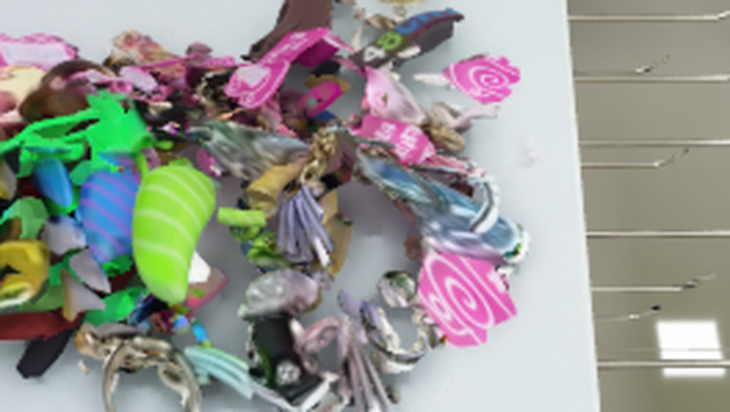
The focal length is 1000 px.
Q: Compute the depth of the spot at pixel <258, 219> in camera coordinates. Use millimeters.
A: 337 mm
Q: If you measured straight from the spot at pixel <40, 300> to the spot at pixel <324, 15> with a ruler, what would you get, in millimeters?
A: 160 mm
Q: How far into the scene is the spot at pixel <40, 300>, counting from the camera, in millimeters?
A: 351 mm
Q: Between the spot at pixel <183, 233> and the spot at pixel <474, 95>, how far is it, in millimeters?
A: 152 mm
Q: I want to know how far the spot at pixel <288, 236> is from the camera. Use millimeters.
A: 333 mm
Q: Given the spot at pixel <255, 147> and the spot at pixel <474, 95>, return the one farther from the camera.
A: the spot at pixel <474, 95>
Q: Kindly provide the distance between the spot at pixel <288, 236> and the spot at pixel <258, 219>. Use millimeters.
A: 12 mm
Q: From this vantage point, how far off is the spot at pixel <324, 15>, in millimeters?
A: 424 mm
